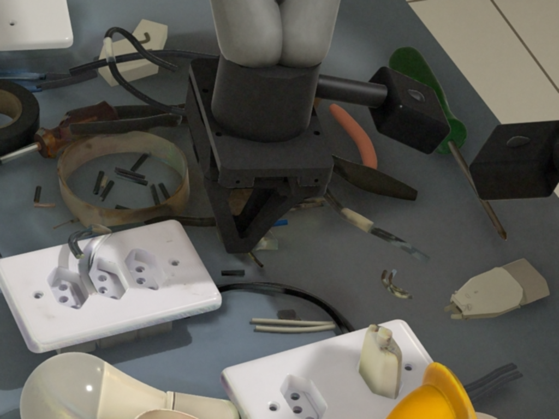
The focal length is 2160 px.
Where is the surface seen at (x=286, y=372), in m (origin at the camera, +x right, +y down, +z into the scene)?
(0.004, 0.091, 1.202)

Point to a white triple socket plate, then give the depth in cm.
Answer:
[130,289], 124.4 cm

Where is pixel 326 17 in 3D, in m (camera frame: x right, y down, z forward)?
(0.026, -0.106, 1.185)

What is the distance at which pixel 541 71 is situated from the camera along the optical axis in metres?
2.671

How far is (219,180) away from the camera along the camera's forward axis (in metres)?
1.192

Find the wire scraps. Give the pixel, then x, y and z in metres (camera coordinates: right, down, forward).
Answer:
[400, 293], at (0.073, 0.051, 1.306)

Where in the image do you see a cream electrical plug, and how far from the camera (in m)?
(492,299), 1.289 m

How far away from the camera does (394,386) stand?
3.901ft

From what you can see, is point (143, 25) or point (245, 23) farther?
point (143, 25)

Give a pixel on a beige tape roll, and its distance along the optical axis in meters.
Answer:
[159, 149], 1.383 meters

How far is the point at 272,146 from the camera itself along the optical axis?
1205 mm

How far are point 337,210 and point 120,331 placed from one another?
0.193 metres

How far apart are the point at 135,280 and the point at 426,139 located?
0.619 ft

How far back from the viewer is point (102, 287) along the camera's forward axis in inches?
49.48

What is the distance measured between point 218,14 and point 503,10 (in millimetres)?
1621

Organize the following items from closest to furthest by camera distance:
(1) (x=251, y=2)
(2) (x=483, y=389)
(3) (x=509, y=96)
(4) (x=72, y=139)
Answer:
1. (1) (x=251, y=2)
2. (2) (x=483, y=389)
3. (4) (x=72, y=139)
4. (3) (x=509, y=96)

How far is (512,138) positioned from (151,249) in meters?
0.270

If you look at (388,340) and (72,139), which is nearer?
(388,340)

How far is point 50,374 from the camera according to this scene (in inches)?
45.83

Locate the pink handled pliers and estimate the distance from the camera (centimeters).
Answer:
(357,173), 137.7 centimeters

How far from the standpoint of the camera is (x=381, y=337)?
3.875 ft

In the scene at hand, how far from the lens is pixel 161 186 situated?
1366 mm
